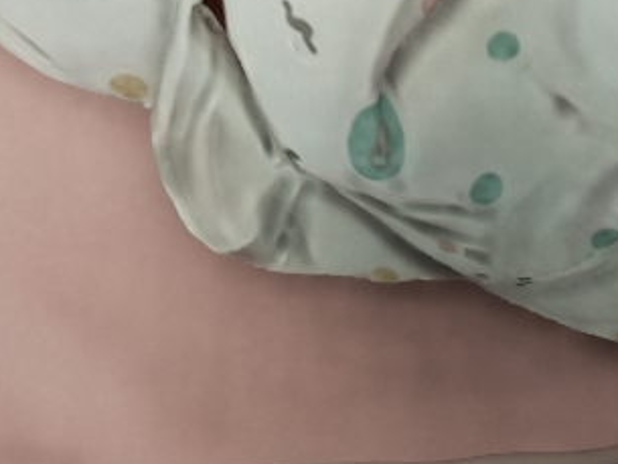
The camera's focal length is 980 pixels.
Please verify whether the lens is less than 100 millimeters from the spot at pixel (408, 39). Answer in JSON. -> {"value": false}
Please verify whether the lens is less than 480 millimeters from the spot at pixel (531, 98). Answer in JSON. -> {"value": true}
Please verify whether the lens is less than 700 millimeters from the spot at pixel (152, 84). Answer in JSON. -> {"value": true}
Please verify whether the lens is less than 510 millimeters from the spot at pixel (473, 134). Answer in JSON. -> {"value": true}
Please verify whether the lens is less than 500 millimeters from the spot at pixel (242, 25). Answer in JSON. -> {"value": true}
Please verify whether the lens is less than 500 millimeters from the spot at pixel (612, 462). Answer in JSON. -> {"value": true}
